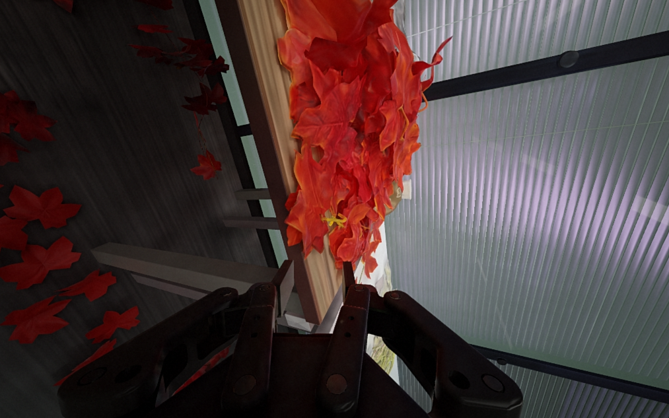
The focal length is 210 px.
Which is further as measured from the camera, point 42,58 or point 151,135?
point 151,135

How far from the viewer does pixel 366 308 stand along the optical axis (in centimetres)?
9.7

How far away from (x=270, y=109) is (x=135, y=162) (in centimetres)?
78.2

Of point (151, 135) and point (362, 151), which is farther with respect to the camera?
point (151, 135)

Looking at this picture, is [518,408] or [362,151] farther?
[362,151]

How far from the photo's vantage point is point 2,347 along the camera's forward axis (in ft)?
1.582

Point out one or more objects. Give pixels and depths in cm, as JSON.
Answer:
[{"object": "red garland", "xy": [204, 56], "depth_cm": 84.6}, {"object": "red maple leaves", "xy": [30, 210], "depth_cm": 48.7}, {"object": "red maple leaf", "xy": [333, 119], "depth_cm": 25.9}]

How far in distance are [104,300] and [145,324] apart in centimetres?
15.9

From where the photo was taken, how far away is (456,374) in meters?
0.066

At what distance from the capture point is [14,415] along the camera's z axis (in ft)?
1.635

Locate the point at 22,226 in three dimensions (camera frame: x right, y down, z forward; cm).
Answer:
(-70.5, 3.7, 47.0)

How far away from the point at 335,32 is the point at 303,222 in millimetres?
208

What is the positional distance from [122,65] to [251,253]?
89.0 cm

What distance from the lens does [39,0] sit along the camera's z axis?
0.520 m

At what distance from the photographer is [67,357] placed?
56.9 centimetres

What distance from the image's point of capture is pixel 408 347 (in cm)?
10.2

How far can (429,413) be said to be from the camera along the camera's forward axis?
6.3 centimetres

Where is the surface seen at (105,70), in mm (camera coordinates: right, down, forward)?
(-694, -423, 627)
